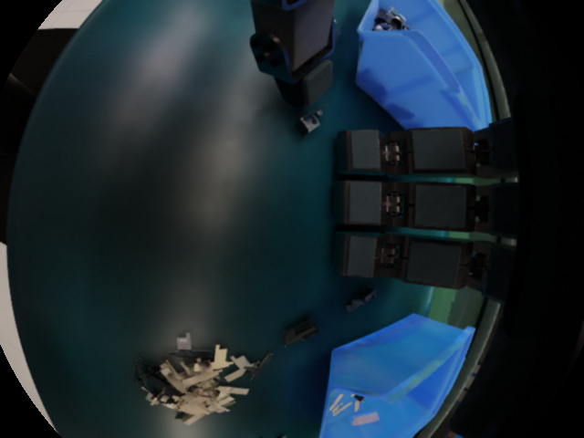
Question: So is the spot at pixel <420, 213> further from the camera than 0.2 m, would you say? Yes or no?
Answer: No.

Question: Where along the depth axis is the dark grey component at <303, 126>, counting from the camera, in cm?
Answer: Approximately 11.0 cm.

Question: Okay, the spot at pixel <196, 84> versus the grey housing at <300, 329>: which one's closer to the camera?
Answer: The spot at pixel <196, 84>.

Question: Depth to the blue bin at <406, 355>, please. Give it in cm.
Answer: Approximately 11.6 cm.

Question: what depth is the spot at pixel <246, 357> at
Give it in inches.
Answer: Approximately 4.4 in.

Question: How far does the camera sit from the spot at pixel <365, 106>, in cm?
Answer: Approximately 14.0 cm.

